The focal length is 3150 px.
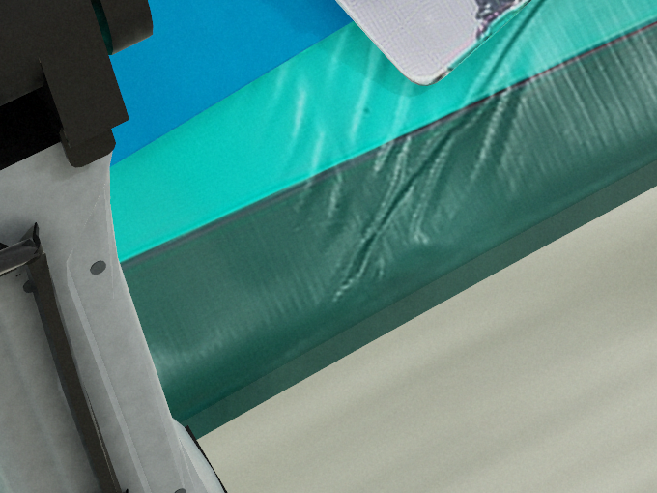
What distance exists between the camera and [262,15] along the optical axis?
1106 millimetres

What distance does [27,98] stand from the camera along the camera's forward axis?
28.48 inches

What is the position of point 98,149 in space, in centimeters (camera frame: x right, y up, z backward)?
(-5.2, 2.2, -71.7)

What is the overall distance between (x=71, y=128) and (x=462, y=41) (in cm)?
40.3

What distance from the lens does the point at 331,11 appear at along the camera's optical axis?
1106 mm

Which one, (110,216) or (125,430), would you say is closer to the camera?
(110,216)

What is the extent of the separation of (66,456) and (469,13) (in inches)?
13.80

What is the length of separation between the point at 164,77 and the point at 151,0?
0.099 feet

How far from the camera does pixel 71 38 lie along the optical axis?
0.687 metres

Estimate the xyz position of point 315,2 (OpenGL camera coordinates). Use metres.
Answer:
(-0.005, 0.086, -1.108)

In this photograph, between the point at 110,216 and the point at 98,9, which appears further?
the point at 110,216

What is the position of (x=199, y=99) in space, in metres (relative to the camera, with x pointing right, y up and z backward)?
(-0.045, 0.051, -1.094)

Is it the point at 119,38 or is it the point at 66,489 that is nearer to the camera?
the point at 119,38

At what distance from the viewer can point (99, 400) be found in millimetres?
781

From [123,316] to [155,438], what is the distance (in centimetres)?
4.8

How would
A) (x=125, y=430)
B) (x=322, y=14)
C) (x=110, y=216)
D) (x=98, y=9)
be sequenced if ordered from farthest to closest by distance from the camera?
(x=322, y=14) > (x=125, y=430) > (x=110, y=216) > (x=98, y=9)

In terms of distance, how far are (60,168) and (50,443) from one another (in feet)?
0.308

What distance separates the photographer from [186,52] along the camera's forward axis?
3.612 ft

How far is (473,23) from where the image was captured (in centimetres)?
109.3

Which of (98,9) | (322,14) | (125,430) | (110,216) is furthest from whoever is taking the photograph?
(322,14)

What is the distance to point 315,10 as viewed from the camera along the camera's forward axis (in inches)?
43.56

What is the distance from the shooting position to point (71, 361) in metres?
0.757

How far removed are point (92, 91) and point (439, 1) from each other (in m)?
0.406
